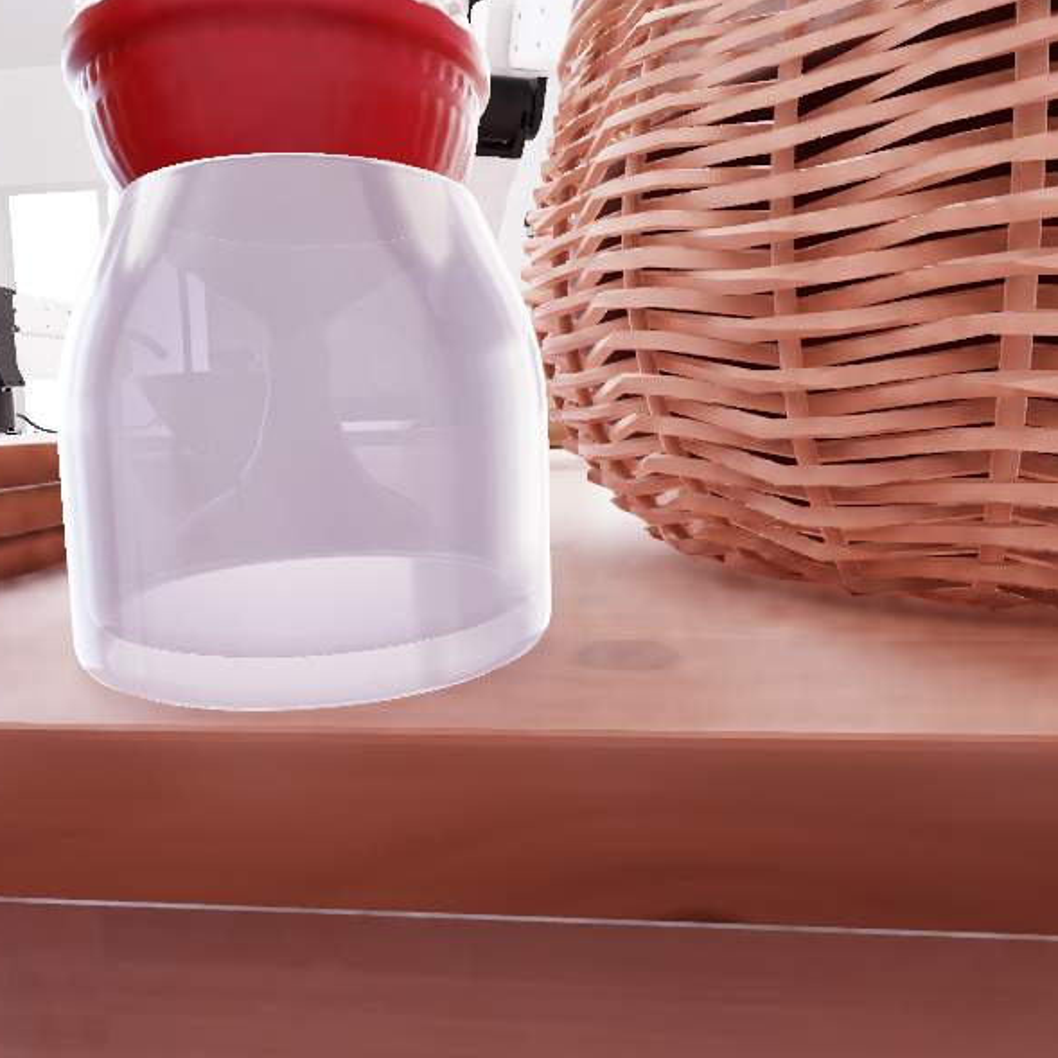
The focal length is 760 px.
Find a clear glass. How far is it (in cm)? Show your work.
Location: (241, 473)
Edges: (295, 152), (309, 709)
Span in pixels = √((309 - 295)² + (709 - 152)²) = 557 px
True span ≈ 6.9 cm
Depth = focal length × true span / span in pixels = 760 × 6.9 / 557 = 9.4 cm
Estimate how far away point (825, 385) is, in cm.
10.8
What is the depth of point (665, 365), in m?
0.13
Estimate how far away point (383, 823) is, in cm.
8.8
